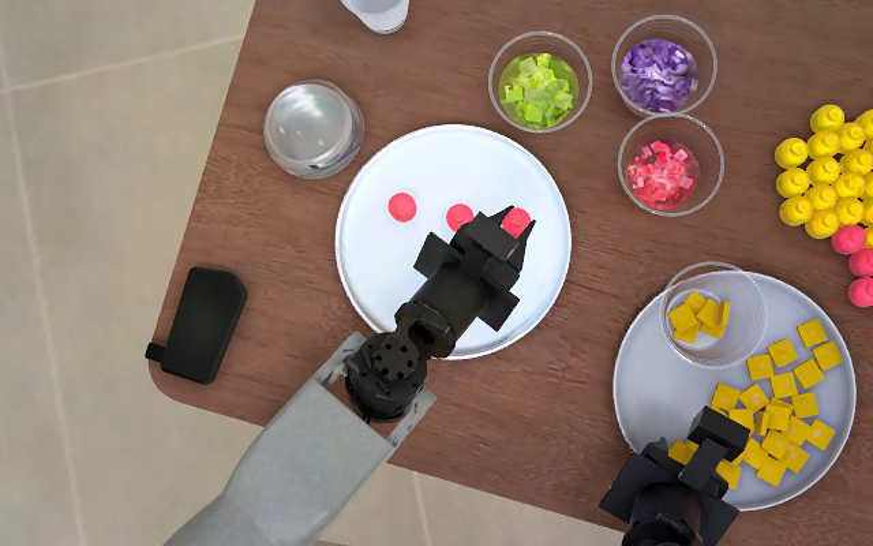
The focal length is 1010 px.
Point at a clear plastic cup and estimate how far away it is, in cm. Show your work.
Position in the image: (753, 303)
Edge pixels: (659, 315), (767, 315)
Apparent size = 767 - 659 = 108 px
Physical size ~ 9.8 cm
Depth = focal length * physical size / apparent size = 1010 * 9.8 / 108 = 91.6 cm
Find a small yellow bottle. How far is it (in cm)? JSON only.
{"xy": [854, 182], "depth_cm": 98.4}
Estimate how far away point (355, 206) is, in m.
1.042
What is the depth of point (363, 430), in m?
0.834
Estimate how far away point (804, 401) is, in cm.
99.0
